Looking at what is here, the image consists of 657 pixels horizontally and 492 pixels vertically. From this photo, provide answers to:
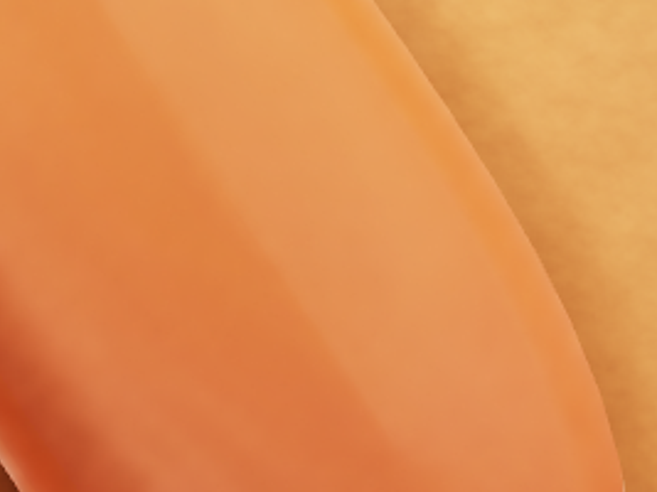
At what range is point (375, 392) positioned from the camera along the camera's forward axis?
0.15 m

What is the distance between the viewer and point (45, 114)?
15.1cm

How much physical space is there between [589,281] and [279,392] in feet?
0.12

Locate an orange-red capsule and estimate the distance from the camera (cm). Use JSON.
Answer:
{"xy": [348, 468], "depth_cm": 14.5}

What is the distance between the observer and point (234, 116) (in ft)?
0.50

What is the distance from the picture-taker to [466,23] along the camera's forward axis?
182 millimetres

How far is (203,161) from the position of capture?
0.495 ft

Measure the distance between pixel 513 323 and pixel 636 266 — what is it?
0.089 feet

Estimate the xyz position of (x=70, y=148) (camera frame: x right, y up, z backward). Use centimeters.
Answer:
(-1.7, 0.6, -15.1)

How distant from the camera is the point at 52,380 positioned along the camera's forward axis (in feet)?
0.48

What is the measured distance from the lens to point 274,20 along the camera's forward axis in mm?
157

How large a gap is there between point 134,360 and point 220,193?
1.3cm

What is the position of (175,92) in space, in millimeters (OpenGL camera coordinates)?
(-10, 10, -152)

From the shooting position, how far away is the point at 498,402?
149 mm
